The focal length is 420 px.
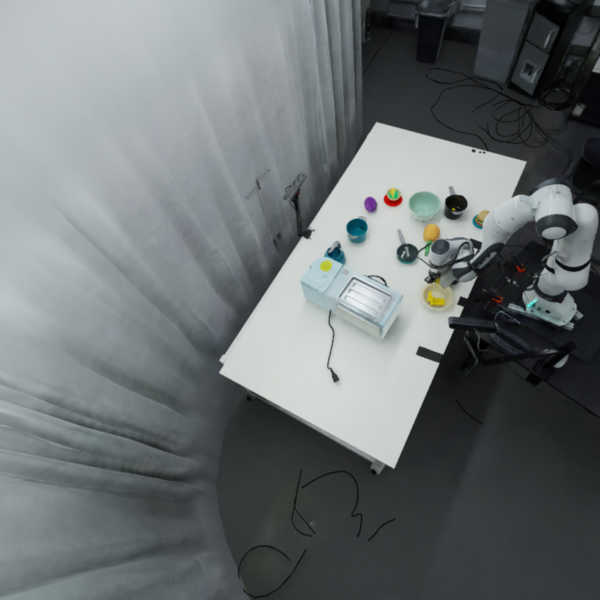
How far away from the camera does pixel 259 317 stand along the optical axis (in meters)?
2.151

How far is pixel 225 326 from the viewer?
2316 mm

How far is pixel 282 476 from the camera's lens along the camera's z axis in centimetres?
253.0

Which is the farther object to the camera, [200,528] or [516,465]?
[516,465]

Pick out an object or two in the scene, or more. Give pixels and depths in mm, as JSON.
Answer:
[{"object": "light blue toaster oven", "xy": [327, 287], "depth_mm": 1937}, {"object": "beige dish", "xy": [438, 293], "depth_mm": 2073}, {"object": "green bowl", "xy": [418, 203], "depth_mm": 2301}, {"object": "metal tray", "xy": [361, 292], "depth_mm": 1916}]

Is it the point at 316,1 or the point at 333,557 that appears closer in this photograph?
the point at 316,1

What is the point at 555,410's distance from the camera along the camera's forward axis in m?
2.483

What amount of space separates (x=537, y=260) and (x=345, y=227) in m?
0.972

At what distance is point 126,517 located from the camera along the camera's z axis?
1510 millimetres

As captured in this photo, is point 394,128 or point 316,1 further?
point 394,128

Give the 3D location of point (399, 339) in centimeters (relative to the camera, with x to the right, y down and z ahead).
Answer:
(47.7, 18.9, 199.6)

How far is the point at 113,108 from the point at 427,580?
2.572m

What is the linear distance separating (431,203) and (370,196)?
1.124ft

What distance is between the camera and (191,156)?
5.143 feet

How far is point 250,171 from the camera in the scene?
76.63 inches

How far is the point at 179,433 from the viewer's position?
1987 mm

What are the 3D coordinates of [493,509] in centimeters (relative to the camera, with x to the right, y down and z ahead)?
(106.9, 115.9, 230.3)

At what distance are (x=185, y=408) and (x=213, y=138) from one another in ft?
4.321
